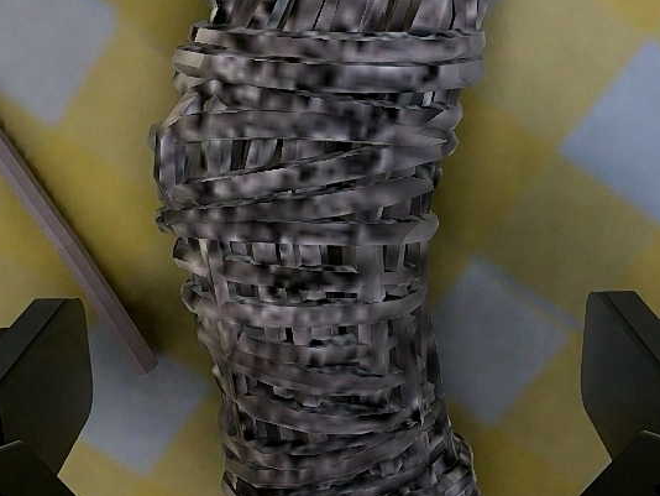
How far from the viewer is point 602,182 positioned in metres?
0.170

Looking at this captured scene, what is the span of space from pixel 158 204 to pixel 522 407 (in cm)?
8.9

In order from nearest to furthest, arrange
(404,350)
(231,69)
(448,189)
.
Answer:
1. (231,69)
2. (404,350)
3. (448,189)

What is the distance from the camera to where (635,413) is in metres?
0.122

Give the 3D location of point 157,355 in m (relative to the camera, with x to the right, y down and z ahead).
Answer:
(-0.036, 0.023, 0.183)

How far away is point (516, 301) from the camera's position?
0.586 ft

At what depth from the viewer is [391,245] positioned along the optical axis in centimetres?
14.2

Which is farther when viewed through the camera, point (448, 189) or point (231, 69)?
point (448, 189)

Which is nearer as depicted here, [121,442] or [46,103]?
[46,103]

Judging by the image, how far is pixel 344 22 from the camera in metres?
0.127

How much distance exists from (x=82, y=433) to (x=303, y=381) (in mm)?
69

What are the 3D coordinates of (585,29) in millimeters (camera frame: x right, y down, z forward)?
(49, -42, 161)

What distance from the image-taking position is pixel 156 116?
16.6cm

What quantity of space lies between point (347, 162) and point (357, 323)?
2.8 cm

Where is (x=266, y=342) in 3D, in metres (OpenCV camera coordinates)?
(-0.011, 0.016, 0.145)

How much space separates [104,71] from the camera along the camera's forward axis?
0.536ft

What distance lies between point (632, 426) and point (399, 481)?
47 millimetres

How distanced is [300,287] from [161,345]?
0.176 ft

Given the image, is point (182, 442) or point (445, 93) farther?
point (182, 442)

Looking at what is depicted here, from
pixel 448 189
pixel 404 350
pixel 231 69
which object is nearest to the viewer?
pixel 231 69

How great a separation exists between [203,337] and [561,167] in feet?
0.254

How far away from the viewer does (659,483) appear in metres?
0.080

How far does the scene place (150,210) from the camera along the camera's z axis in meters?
0.172
